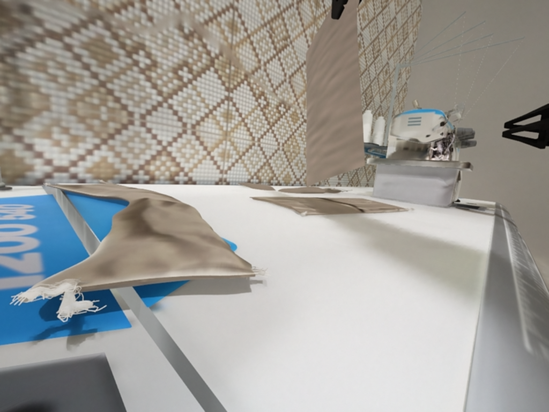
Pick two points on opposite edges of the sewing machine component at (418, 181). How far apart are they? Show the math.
Physical size ≈ 10.2 cm
Opposite edges: (418, 202), (420, 159)
Size in the image = sqrt((420 - 418)^2 + (202 - 159)^2) = 43 px
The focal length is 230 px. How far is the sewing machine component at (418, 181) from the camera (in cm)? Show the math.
Distance from the camera = focal length * physical size / size in the image = 230 * 10.2 / 43 = 54.6 cm
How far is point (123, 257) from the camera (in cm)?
10.4
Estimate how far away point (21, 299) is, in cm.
6.4
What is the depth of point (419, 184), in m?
0.56
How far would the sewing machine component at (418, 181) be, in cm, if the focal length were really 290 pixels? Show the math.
Distance from the camera = focal length * physical size / size in the image = 290 * 10.2 / 43 = 68.8 cm
